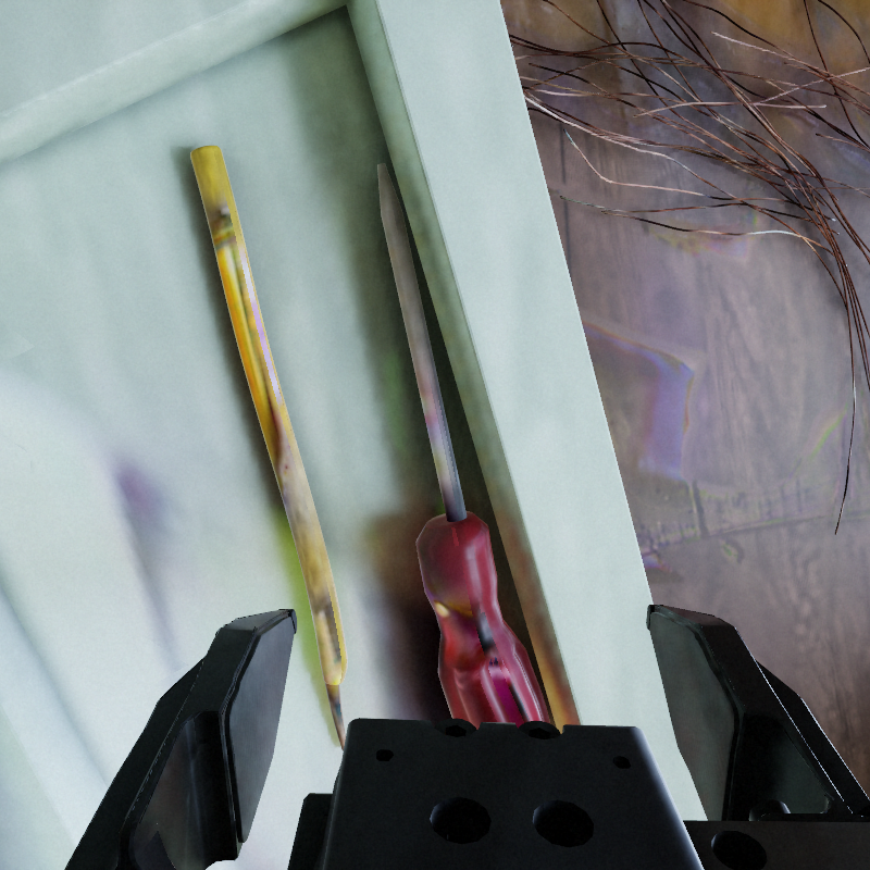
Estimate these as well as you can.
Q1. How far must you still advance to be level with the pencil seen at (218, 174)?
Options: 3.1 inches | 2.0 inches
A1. 2.0 inches

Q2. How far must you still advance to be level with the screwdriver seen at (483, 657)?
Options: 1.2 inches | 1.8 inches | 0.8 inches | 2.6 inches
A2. 1.2 inches

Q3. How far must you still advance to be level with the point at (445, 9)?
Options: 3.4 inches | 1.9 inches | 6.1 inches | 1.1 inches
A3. 1.9 inches

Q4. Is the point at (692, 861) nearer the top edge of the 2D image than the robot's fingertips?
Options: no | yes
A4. no

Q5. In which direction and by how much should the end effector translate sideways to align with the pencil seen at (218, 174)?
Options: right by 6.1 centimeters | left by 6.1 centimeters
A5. left by 6.1 centimeters

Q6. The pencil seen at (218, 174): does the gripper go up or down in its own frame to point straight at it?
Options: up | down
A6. up

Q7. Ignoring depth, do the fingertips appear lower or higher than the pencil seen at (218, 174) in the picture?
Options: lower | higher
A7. lower

